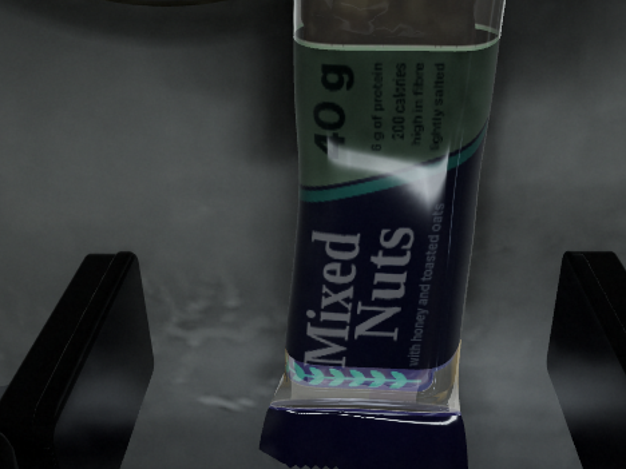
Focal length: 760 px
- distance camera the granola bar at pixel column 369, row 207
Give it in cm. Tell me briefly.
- Roughly 13.2 cm from the viewpoint.
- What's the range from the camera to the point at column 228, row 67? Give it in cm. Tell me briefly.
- Depth: 14.2 cm.
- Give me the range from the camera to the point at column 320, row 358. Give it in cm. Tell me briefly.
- Depth: 14.9 cm.
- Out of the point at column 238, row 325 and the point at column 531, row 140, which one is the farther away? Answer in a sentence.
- That's the point at column 238, row 325.
